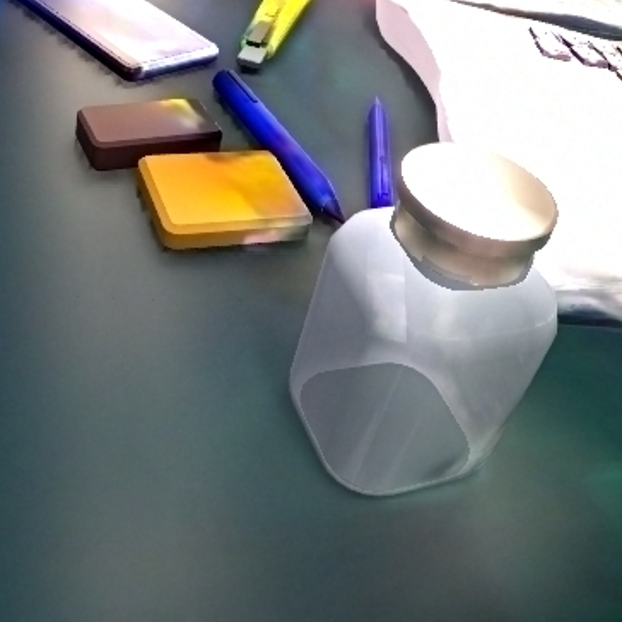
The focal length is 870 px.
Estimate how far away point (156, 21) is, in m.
0.54
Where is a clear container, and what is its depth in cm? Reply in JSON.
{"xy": [368, 371], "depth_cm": 25.4}
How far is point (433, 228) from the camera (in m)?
0.24
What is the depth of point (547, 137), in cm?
44.5
